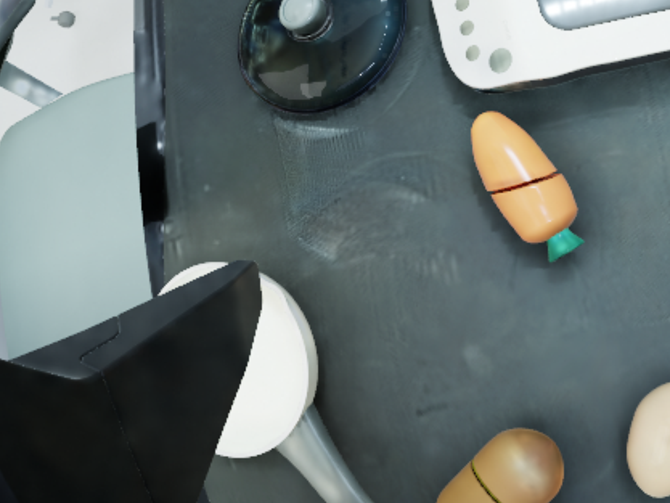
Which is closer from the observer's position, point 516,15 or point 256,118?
point 516,15

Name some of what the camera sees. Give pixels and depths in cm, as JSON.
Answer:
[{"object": "pot lid", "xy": [293, 18], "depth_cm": 31.2}, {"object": "toy kiwi", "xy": [514, 458], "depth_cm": 24.6}]

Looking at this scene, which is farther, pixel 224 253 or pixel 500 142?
pixel 224 253

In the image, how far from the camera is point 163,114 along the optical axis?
15.46 inches

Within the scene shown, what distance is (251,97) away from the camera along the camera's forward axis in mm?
359

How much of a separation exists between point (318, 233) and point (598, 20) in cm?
19.2

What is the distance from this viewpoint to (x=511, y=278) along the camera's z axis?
28.8 centimetres

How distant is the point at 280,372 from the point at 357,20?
0.692ft

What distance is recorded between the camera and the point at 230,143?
1.196 feet

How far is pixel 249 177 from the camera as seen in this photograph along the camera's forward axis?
0.357 metres

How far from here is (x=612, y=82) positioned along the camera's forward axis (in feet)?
0.871

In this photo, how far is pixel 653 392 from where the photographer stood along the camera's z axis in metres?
0.235

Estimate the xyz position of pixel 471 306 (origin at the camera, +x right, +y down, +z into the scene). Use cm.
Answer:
(7.1, 2.9, 29.7)

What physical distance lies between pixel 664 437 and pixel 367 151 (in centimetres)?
21.7

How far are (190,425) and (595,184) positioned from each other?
0.810 feet

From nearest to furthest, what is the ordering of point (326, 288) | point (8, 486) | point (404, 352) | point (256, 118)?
point (8, 486) < point (404, 352) < point (326, 288) < point (256, 118)

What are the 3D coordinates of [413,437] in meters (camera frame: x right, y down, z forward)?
(0.042, 0.104, 0.309)

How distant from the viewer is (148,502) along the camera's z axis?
0.075m
